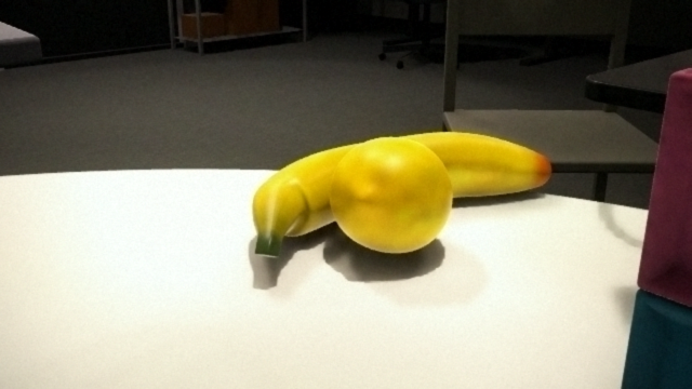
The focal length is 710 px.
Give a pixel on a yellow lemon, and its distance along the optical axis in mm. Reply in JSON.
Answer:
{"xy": [400, 180], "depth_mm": 288}

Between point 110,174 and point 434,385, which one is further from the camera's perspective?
point 110,174

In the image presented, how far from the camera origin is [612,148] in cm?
145.8

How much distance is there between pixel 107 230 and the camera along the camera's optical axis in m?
0.346

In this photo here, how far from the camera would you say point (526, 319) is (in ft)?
0.874

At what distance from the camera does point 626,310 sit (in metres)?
0.272

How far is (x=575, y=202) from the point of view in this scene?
1.249 feet

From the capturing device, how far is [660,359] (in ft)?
0.590

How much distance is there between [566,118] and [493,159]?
1407 mm

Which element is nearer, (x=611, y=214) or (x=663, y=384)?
(x=663, y=384)

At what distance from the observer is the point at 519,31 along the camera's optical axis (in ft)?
5.536

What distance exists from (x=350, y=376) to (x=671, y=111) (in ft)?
0.425

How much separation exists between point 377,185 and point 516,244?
84mm

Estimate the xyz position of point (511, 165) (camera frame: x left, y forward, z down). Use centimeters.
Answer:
(-8.8, 37.5, -1.5)

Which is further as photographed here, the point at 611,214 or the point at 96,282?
the point at 611,214

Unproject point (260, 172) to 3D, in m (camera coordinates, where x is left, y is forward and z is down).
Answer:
(0.052, 0.429, -0.013)

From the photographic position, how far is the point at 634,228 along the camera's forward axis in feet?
1.140

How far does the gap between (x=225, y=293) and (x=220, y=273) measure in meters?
0.018
